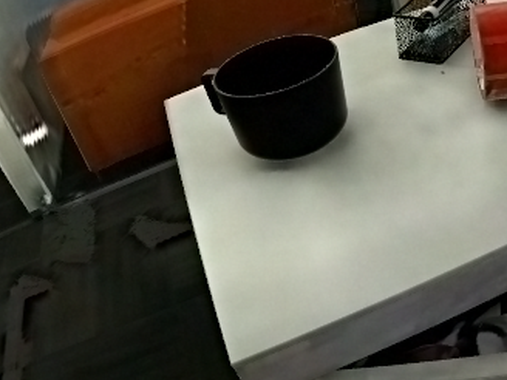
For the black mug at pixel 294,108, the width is 11.6 cm.
